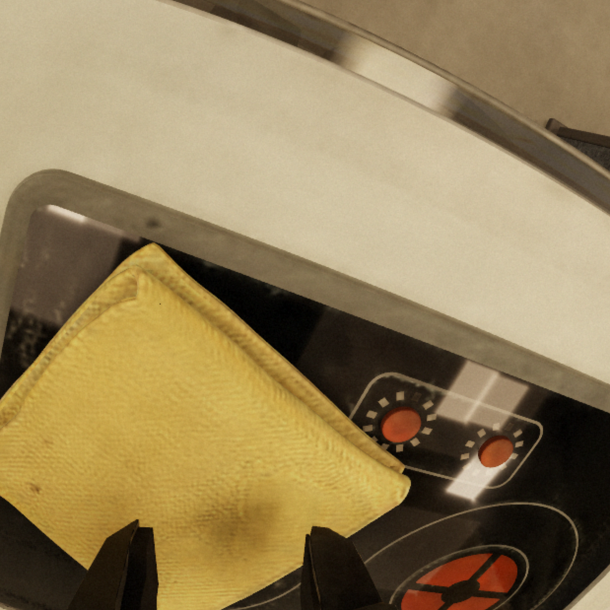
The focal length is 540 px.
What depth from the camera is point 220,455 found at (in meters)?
0.136

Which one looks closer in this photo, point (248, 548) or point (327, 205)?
point (327, 205)

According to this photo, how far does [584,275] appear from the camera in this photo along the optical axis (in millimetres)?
145

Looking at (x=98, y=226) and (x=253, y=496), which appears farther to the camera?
(x=253, y=496)

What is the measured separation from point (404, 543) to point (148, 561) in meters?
0.102

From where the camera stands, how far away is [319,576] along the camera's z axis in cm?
10.6

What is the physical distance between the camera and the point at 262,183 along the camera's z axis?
12.5 centimetres

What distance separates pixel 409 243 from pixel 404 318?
0.064 feet

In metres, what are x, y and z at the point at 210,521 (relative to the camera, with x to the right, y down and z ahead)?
(-0.026, 0.064, 0.146)

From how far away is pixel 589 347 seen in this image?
0.156 m

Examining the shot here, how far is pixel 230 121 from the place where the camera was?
0.118 meters

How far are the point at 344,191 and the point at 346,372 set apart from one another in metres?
0.048

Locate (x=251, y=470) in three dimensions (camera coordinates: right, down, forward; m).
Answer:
(-0.014, 0.045, 0.139)

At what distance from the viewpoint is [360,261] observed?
13.5 cm

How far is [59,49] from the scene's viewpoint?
0.105 metres

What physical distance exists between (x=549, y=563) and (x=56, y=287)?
0.712 ft
